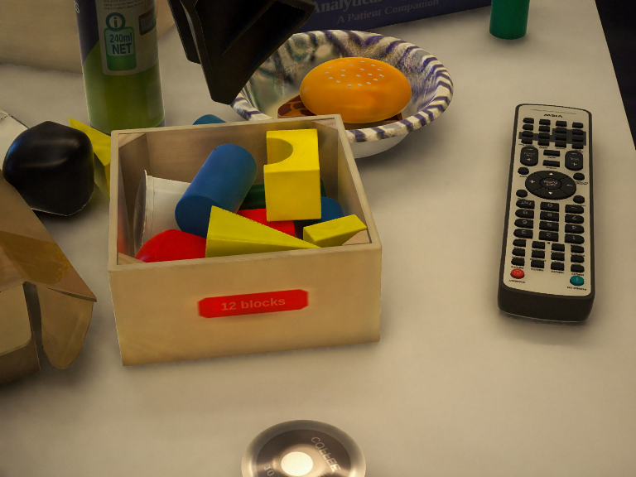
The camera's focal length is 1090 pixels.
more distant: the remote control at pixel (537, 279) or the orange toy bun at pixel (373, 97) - The orange toy bun
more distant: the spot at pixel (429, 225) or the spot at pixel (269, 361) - The spot at pixel (429, 225)
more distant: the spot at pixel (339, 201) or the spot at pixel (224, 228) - The spot at pixel (339, 201)
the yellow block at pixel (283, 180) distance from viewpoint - 57.7 centimeters
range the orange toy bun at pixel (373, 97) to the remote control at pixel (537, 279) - 18.5 centimeters
